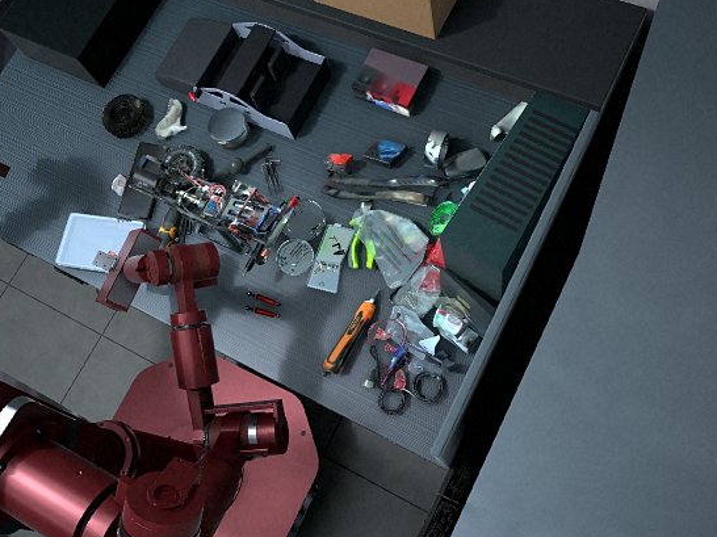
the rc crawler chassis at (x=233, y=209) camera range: 1.3m.
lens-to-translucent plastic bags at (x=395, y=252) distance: 1.4m.
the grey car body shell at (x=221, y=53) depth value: 1.6m.
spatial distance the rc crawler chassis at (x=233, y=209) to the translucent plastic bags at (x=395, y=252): 0.3m.
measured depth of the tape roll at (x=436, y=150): 1.4m.
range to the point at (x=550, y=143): 1.1m.
